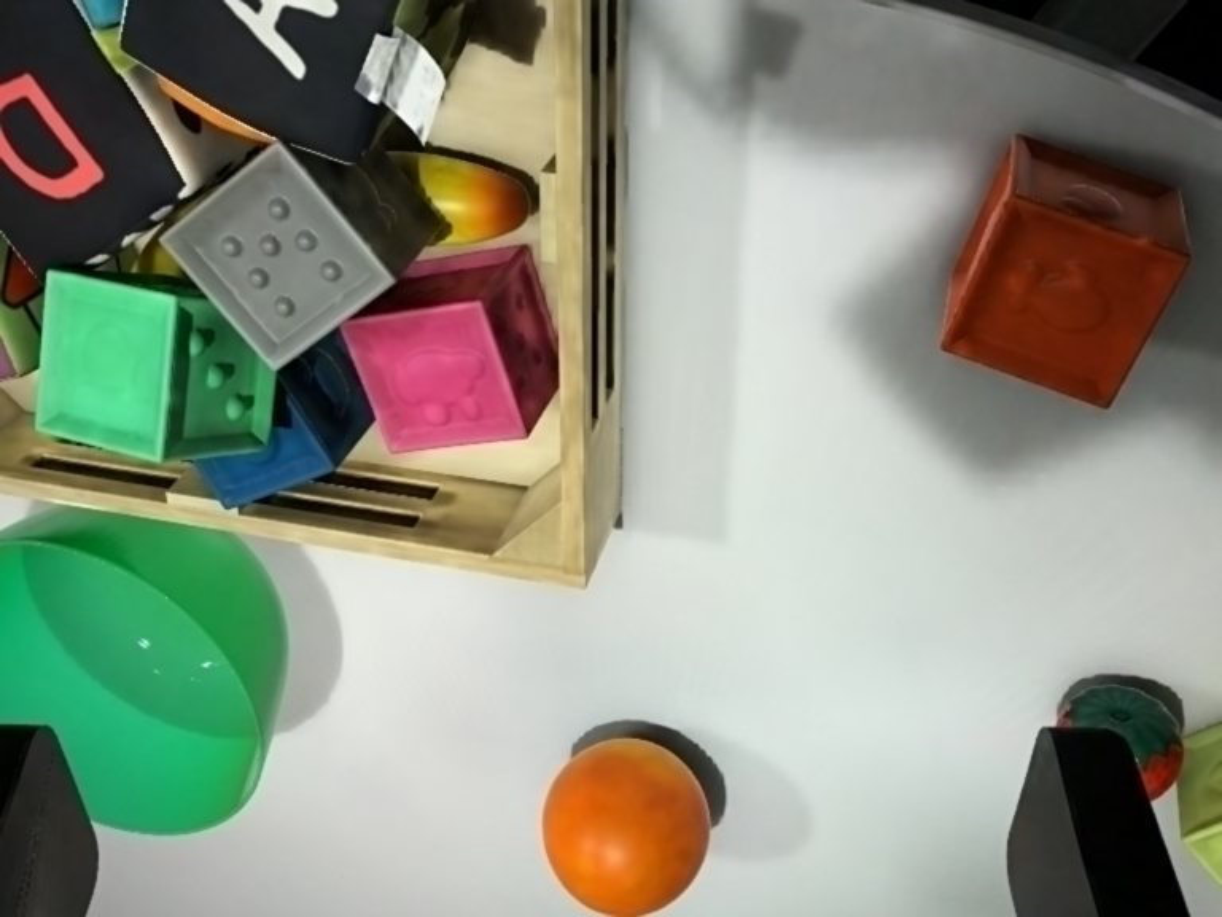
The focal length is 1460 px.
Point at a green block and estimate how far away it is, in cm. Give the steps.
Pixel: (194, 382)
Edge pixels: (39, 359), (276, 377)
Apparent size = sqrt((276 - 39)^2 + (377 - 359)^2) = 238 px
Real size: about 7.5 cm
Depth = focal length * real size / apparent size = 1460 * 7.5 / 238 = 46.0 cm
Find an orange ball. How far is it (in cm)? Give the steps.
Pixel: (638, 806)
Edge pixels: (542, 827), (709, 827)
Apparent size = 709 - 542 = 167 px
Real size: about 6.8 cm
Depth = focal length * real size / apparent size = 1460 * 6.8 / 167 = 59.4 cm
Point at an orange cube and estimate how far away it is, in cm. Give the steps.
Pixel: (1078, 325)
Edge pixels: (1030, 381), (1109, 164)
Apparent size = sqrt((1109 - 1030)^2 + (381 - 164)^2) = 231 px
Real size: about 7.4 cm
Depth = focal length * real size / apparent size = 1460 * 7.4 / 231 = 46.8 cm
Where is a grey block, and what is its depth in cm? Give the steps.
Pixel: (290, 271)
Edge pixels: (217, 308), (394, 163)
Apparent size = sqrt((394 - 217)^2 + (308 - 163)^2) = 229 px
Real size: about 7.5 cm
Depth = focal length * real size / apparent size = 1460 * 7.5 / 229 = 47.8 cm
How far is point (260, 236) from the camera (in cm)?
44.4
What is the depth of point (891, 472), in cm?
53.1
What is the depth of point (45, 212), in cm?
46.4
